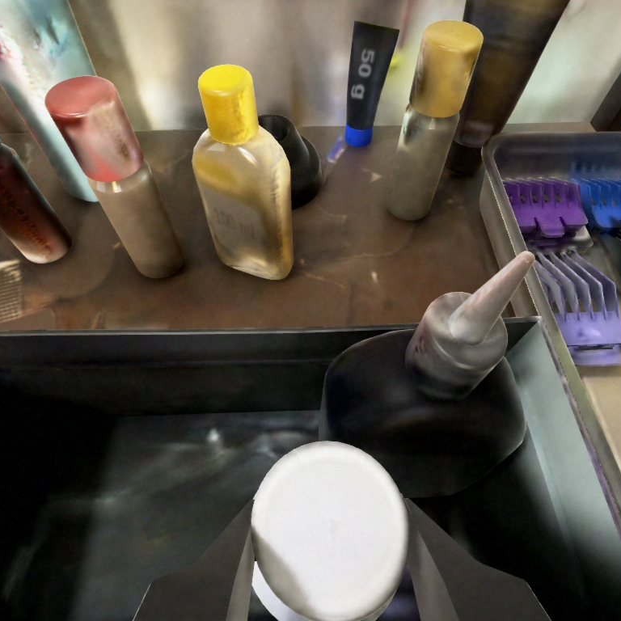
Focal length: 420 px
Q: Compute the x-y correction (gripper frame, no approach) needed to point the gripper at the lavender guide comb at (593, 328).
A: Right by 5.9 inches, up by 0.6 inches
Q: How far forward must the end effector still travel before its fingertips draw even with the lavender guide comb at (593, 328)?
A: 5.2 inches
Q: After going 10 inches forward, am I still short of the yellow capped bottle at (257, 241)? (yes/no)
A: No
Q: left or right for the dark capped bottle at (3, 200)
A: Left
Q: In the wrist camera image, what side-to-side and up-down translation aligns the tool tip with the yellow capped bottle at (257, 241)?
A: Left by 1.3 inches, up by 2.5 inches
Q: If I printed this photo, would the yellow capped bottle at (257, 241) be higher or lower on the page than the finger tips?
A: Higher
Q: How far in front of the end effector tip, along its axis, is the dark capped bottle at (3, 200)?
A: 6.1 inches
